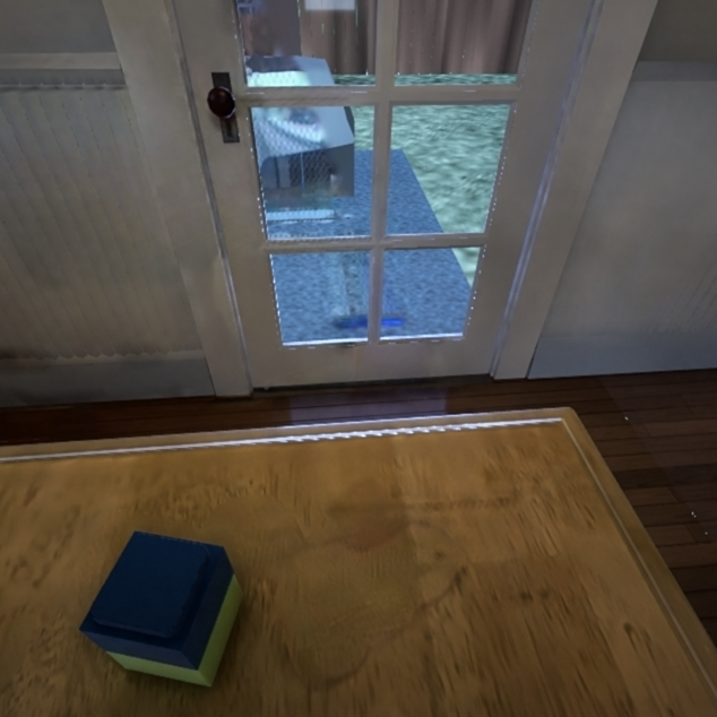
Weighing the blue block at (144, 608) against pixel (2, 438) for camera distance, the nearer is the blue block at (144, 608).
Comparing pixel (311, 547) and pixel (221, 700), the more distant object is pixel (311, 547).
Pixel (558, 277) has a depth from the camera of 135.3 cm.
